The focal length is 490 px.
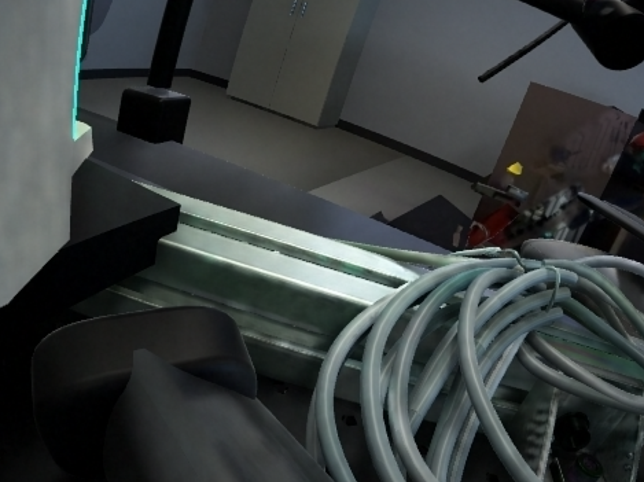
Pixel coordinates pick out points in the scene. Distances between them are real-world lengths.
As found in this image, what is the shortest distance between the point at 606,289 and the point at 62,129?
6.75 inches

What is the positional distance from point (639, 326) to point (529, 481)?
3.44 inches

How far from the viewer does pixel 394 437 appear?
0.311 ft

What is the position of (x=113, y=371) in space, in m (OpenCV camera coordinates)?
(-0.036, 0.021, 0.077)

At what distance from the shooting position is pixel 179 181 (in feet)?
1.067

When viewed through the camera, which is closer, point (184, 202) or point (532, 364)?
point (532, 364)

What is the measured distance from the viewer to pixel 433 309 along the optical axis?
12.0cm

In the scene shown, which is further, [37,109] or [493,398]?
[493,398]

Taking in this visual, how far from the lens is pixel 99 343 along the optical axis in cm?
8.0

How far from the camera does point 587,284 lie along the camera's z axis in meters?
0.157

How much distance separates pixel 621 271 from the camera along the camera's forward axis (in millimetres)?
1004

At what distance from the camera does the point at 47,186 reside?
0.100 m

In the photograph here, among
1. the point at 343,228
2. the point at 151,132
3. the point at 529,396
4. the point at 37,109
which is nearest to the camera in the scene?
the point at 37,109

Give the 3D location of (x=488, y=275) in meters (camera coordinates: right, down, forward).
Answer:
(0.047, 0.009, 0.131)

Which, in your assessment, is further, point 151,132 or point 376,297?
point 151,132

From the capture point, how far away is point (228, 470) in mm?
63

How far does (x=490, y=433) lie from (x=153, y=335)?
0.071m

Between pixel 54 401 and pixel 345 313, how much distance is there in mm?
89

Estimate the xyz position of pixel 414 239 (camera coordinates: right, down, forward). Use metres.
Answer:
(0.065, -0.001, 0.343)

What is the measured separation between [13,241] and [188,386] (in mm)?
49

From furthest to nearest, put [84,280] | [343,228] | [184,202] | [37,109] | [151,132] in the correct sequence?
[151,132], [343,228], [184,202], [84,280], [37,109]

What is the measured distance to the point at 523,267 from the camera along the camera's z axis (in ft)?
0.464

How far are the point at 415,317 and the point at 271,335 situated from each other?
0.055 metres
